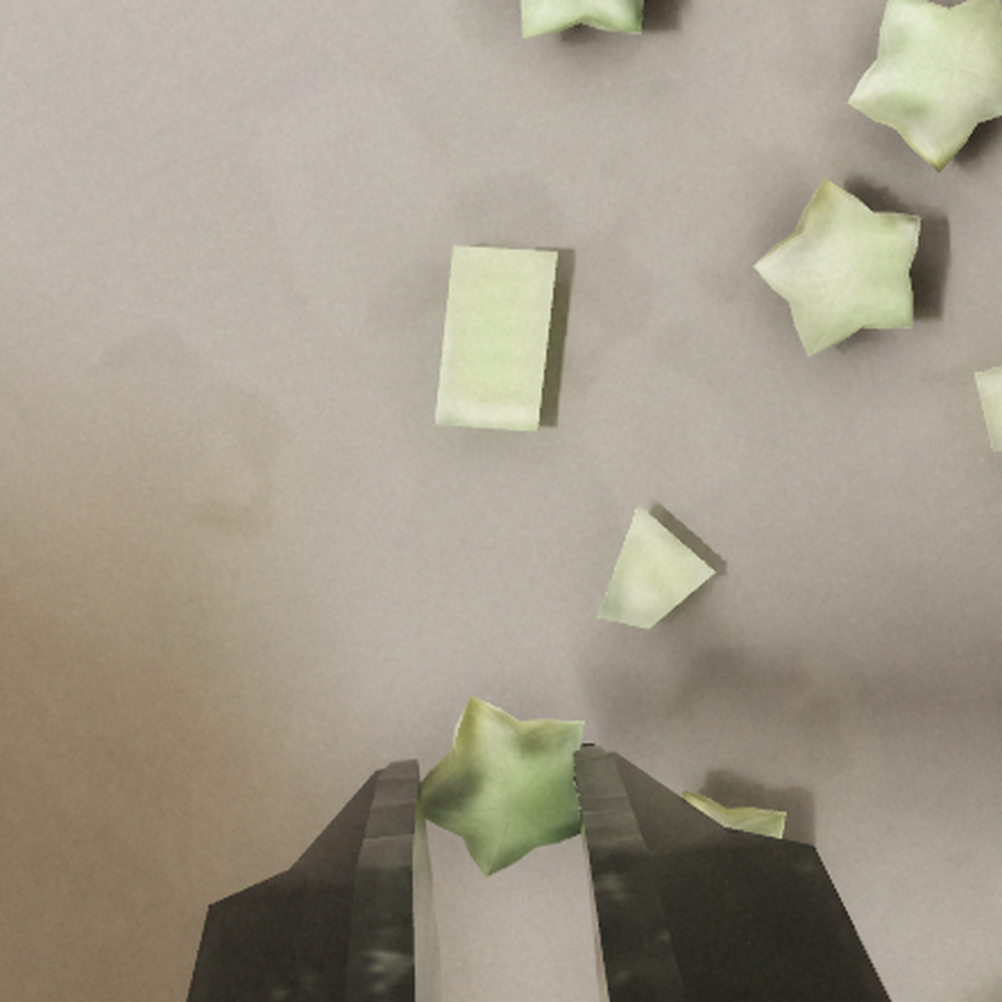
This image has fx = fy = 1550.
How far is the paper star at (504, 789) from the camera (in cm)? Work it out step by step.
True span ≈ 1.4 cm
Edges: (485, 877), (520, 721)
Span in pixels = √((520 − 485)² + (877 − 721)²) = 160 px
Depth = focal length × true span / span in pixels = 1550 × 1.4 / 160 = 13.6 cm
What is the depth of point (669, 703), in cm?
15.9
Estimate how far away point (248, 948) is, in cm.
9.5
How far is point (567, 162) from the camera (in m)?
0.149
